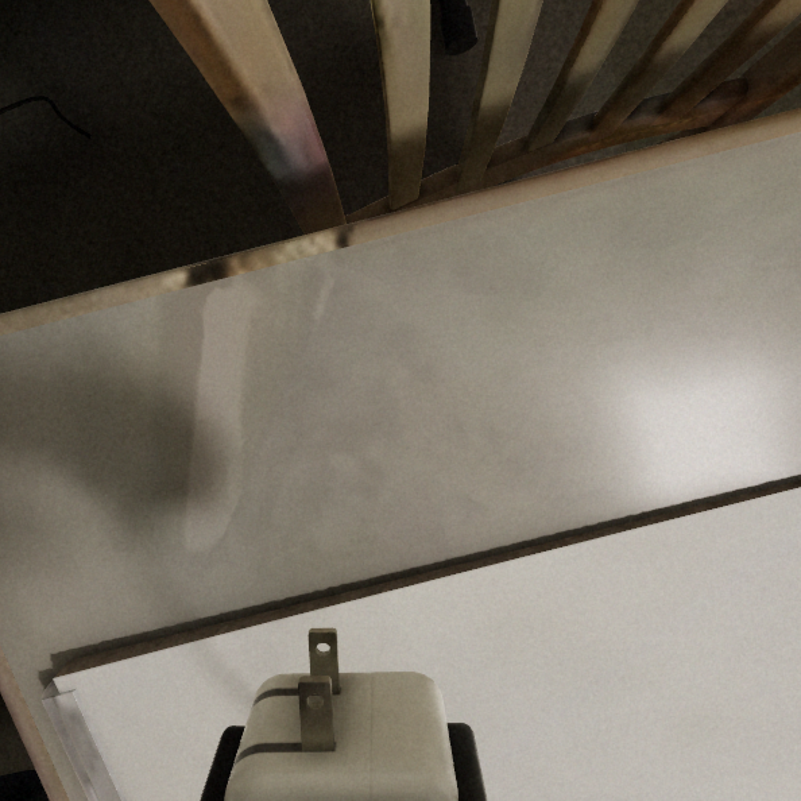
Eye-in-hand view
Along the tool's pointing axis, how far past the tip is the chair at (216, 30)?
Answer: 9.2 centimetres
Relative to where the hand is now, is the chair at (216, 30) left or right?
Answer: Left
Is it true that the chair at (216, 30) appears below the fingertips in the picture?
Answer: No
